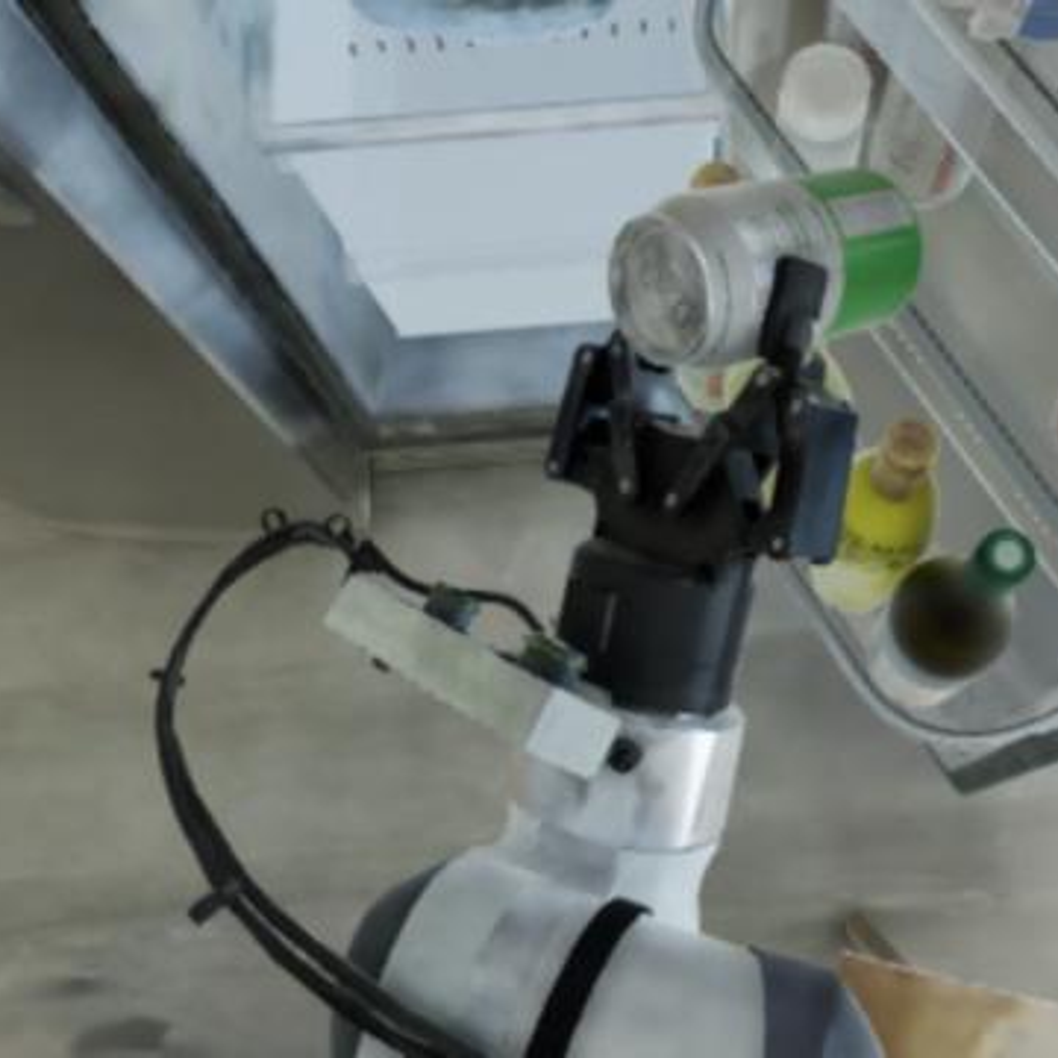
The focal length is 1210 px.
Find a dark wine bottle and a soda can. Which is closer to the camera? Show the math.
Dark wine bottle: pixel (950, 595), depth ≈ 64.4 cm
Soda can: pixel (703, 268), depth ≈ 41.5 cm
Comparison: 41.5 < 64.4
Closer: soda can
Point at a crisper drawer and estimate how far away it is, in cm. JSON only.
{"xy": [633, 166], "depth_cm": 114.0}
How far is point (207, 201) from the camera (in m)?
0.987
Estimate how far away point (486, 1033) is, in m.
0.363
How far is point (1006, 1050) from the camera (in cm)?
82.3
